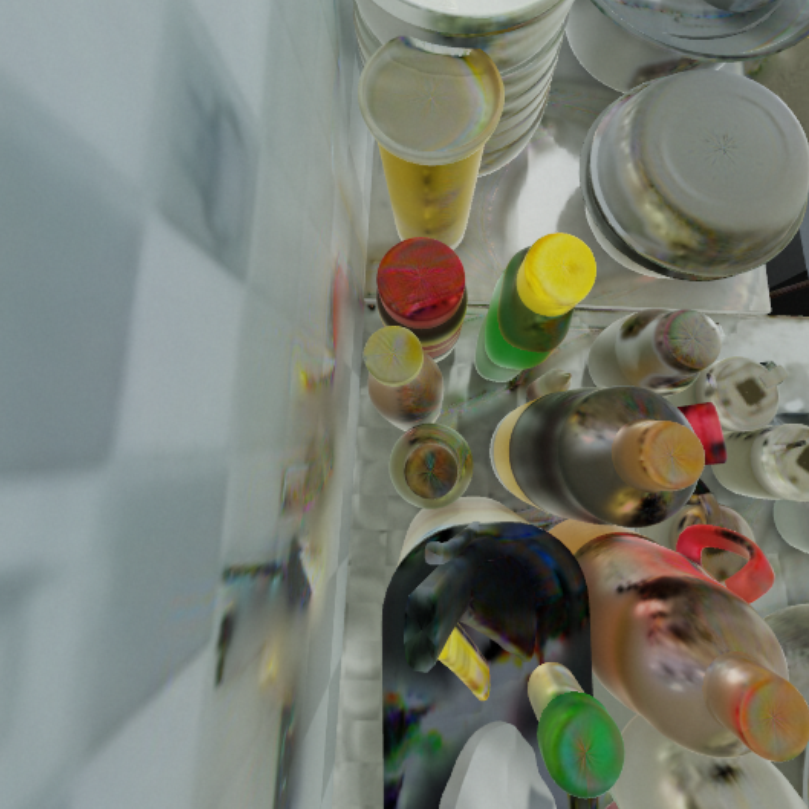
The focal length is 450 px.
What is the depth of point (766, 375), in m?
0.454
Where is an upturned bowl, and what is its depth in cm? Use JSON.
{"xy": [716, 167], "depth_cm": 44.9}
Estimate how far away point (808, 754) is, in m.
0.359
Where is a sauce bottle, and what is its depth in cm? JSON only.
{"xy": [641, 655], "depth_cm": 26.5}
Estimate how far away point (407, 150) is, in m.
0.343
